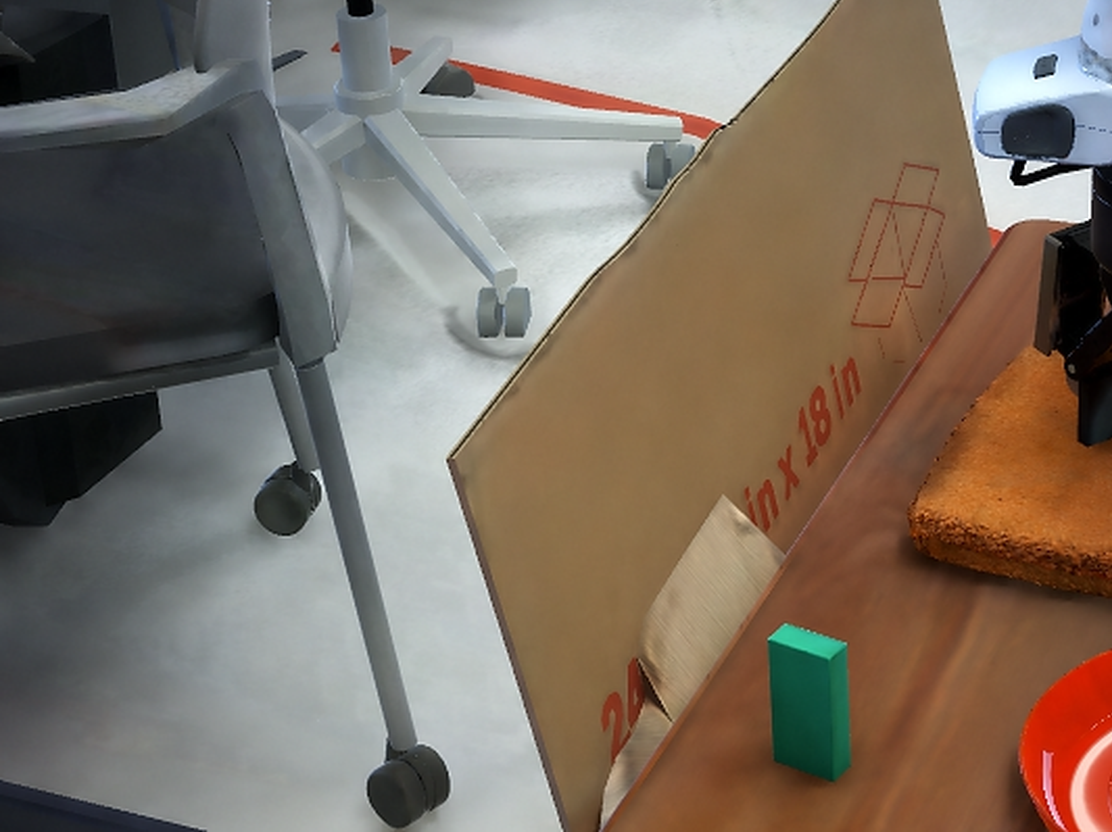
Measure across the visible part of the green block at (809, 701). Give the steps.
Actual span ≈ 3.2 cm
Edges: (770, 704), (848, 700)
Apparent span = √((848 − 770)² + (704 − 700)²) = 78 px
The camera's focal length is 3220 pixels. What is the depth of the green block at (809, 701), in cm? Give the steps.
Distance from the camera = focal length × actual span / apparent span = 3220 × 3.2 / 78 = 132.1 cm
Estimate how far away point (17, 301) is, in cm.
232.6
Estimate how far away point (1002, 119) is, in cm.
132.8
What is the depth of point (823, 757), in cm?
128.2
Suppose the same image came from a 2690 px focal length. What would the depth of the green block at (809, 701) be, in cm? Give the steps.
Distance from the camera = focal length × actual span / apparent span = 2690 × 3.2 / 78 = 110.4 cm
